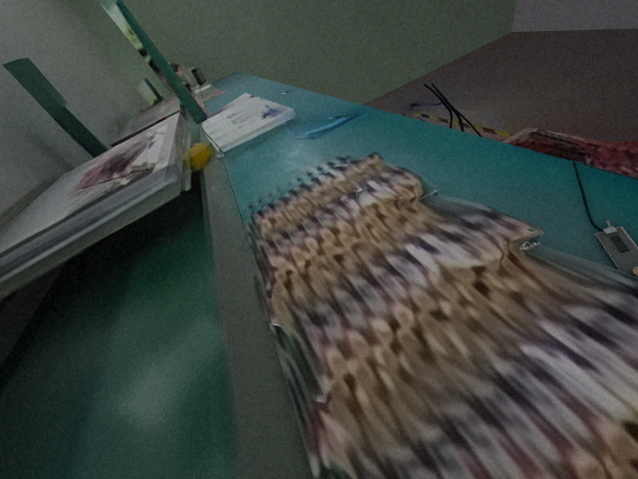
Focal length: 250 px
Query: How much distance lies between the flat white slab at [235, 136] and the yellow tape roll at [193, 155], point to point? (Unit: m) Roughly is fine. Answer in JSON.
Result: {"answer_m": 0.11}
Query: Does the flat white slab at [235, 136] or the point at [358, 301] sit farther from the camera? Answer in JSON.
Result: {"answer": "flat white slab at [235, 136]"}
Query: I want to know how far the flat rectangular slab at [99, 186] is from the camera. (Unit: m) Roughly is fine. Answer in JSON.
Result: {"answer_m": 0.45}
Query: Estimate the distance that separates the flat rectangular slab at [99, 186] and the point at [269, 276]. (Unit: m) Roughly is fine. Answer in JSON.
Result: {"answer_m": 0.46}
Query: What distance separates the yellow tape roll at [193, 155] from the camera? (Unit: m) Roughly is fine. Answer in JSON.
Result: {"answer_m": 0.57}
Query: The point at [622, 443] from the point at [131, 267], distance? (Unit: m) Roughly is fine. Answer in JSON.
Result: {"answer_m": 0.52}
